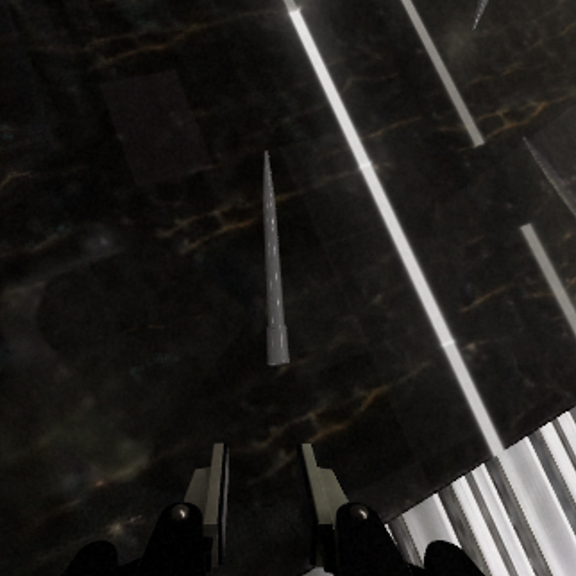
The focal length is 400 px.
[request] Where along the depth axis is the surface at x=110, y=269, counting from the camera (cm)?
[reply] 24.0cm
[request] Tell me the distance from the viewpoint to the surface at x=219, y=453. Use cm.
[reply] 13.6cm
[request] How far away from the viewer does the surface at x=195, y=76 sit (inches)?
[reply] 11.7in
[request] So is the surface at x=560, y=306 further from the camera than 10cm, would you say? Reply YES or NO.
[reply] YES
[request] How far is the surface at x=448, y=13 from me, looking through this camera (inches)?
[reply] 15.2in
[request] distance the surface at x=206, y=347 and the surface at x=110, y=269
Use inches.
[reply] 3.1in
